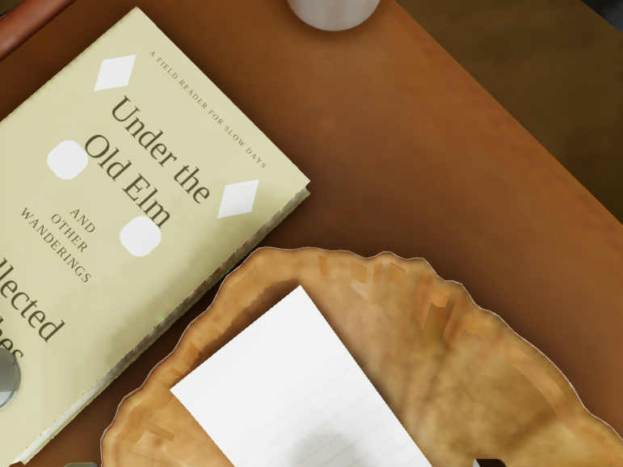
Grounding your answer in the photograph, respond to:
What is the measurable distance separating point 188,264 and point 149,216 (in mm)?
32

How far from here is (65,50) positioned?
0.450 metres

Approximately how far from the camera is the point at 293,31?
452 millimetres

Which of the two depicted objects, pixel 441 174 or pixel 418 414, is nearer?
pixel 418 414

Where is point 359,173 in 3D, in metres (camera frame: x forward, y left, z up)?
(0.439, -0.027, 0.034)

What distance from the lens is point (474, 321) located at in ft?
1.252

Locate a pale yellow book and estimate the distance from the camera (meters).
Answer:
[101,191], 0.404 meters

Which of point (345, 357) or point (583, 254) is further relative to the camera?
point (583, 254)

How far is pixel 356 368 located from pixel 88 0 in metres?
0.261

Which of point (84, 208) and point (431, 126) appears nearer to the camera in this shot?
point (84, 208)

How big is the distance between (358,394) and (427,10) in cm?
65.0

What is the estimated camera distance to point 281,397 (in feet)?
1.284

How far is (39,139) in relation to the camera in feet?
1.338

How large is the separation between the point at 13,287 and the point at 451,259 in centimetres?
22.9

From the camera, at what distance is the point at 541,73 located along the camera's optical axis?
3.018 ft

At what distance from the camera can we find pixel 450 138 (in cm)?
44.2

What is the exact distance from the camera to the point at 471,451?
403mm

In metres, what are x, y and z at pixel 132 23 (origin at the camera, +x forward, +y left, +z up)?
(0.418, 0.096, 0.112)
